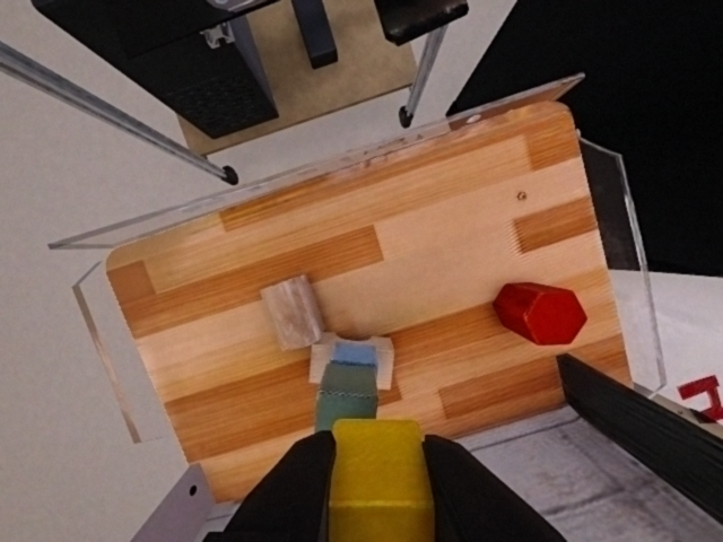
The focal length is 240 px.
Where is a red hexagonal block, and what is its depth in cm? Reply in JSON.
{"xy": [560, 324], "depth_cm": 16.2}
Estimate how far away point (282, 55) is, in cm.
52.8
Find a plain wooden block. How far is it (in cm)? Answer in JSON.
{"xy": [305, 329], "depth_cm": 17.3}
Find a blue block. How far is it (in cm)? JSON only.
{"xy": [362, 352], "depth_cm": 16.1}
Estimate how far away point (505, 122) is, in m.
0.190
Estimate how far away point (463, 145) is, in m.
0.191
